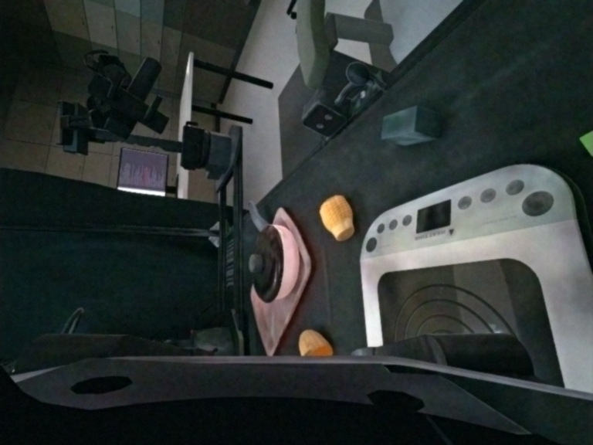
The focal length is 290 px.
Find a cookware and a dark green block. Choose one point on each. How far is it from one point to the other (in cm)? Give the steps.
Cookware: pixel (273, 255), depth ~ 40.9 cm
Dark green block: pixel (418, 129), depth ~ 22.6 cm
Difference across the image ~ 17.1 cm
Depth difference = 40.9 - 22.6 = 18.3 cm
Distance = sqrt(difference across the image**2 + depth difference**2) = sqrt(17.1**2 + 18.3**2) = 25.0 cm
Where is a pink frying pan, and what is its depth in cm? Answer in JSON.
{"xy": [293, 255], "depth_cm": 40.6}
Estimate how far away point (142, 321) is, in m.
0.758
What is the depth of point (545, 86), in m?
0.175
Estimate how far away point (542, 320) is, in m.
0.140
